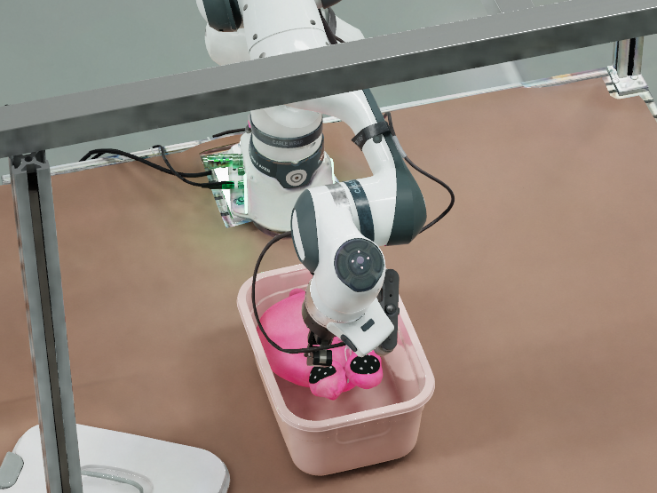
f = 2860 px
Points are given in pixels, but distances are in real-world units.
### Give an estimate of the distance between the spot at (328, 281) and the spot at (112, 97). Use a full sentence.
The distance separating the spot at (328, 281) and the spot at (112, 97) is roughly 79 cm.

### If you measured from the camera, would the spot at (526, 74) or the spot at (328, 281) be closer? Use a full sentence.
In the depth comparison of the spot at (526, 74) and the spot at (328, 281), the closer one is the spot at (328, 281).

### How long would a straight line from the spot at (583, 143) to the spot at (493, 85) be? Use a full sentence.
From the spot at (583, 143) to the spot at (493, 85) it is 125 cm.

